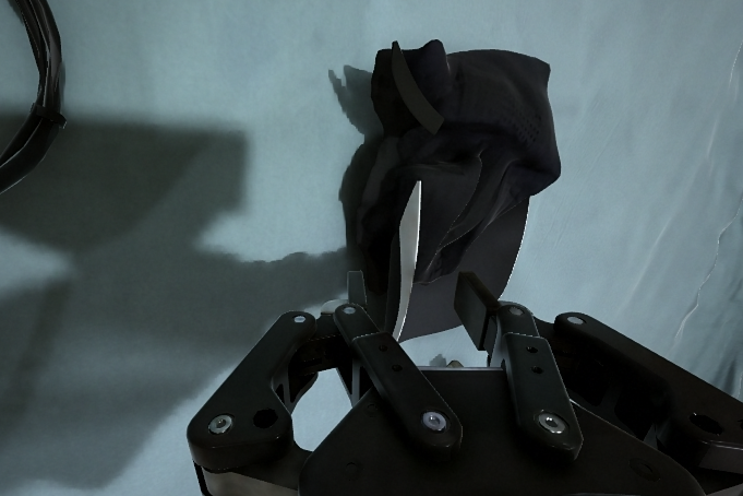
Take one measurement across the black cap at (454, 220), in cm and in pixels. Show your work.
Physical size ≈ 20.9 cm
Edge pixels: (442, 332), (474, 49)
Size in pixels = sqrt((474 - 442)^2 + (332 - 49)^2) = 285 px
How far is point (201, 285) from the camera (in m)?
0.187
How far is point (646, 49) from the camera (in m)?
0.320
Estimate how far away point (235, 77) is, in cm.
15.9
